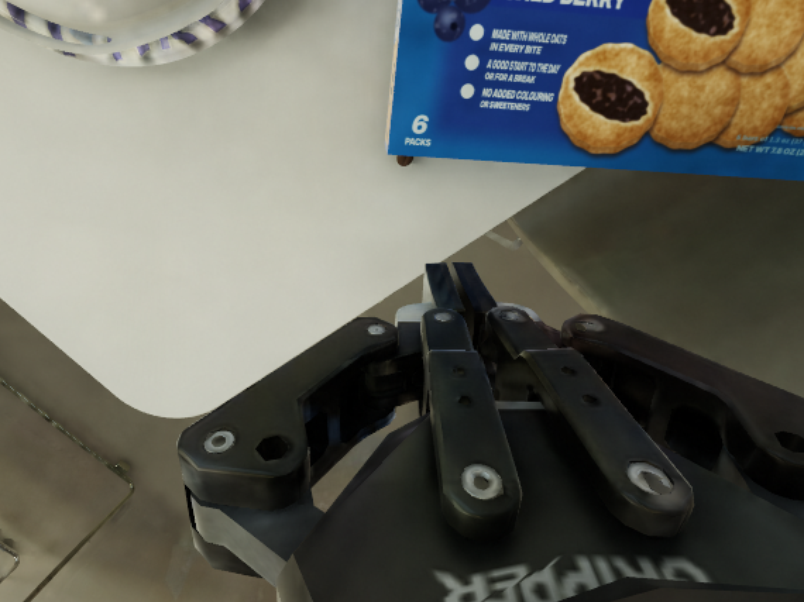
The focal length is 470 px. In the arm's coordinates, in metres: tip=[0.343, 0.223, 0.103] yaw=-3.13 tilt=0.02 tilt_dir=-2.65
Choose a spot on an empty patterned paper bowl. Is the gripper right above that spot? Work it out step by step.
Empty patterned paper bowl: pixel (247, 3)
Going straight down, the gripper lands at: (412, 215)
Gap right in the picture ≈ -0.072 m
Gap up in the picture ≈ 0.095 m
Picture right, in the arm's axes = (cos(yaw), sin(yaw)) = (cos(-3.13), sin(-3.13)) = (-1.000, -0.012)
Picture up, in the arm's axes = (-sin(yaw), cos(yaw)) = (0.012, -1.000)
Move = gap right × picture right + gap up × picture up = -0.072 × (-1.000, -0.012) + 0.095 × (0.012, -1.000) = (0.073, -0.094) m
Target = tip + move = (0.343, 0.223) + (0.073, -0.094) = (0.416, 0.129) m
Length of the move = √(0.073² + (-0.094)²) = 0.119 m
Lined up (within 0.02 m)? 0.119 ≥ 0.02, so no
